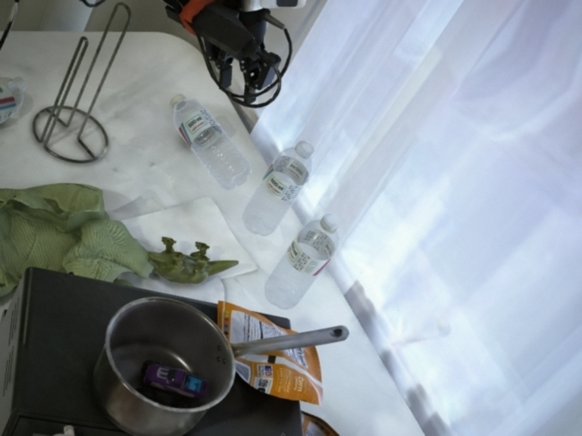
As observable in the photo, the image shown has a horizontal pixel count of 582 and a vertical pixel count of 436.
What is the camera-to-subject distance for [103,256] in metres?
1.61

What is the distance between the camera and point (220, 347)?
4.238 feet

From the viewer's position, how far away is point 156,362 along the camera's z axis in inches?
50.94

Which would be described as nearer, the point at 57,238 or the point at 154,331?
the point at 154,331

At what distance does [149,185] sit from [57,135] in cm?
16.8

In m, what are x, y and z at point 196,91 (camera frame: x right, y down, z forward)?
(-0.172, -0.231, 2.029)

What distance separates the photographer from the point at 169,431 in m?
1.24

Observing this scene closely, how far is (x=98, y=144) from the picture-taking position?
5.997ft

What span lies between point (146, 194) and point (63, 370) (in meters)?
0.57

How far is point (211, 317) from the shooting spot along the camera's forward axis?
141.5 cm

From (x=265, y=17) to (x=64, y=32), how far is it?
537 mm

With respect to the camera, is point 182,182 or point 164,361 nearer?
point 164,361

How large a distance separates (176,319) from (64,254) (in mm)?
347

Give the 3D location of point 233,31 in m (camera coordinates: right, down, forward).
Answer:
(-0.080, -0.257, 1.531)

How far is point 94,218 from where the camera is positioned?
160.2 cm

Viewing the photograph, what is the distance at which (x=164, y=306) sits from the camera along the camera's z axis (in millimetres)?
1294

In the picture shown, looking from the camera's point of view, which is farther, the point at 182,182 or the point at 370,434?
the point at 182,182
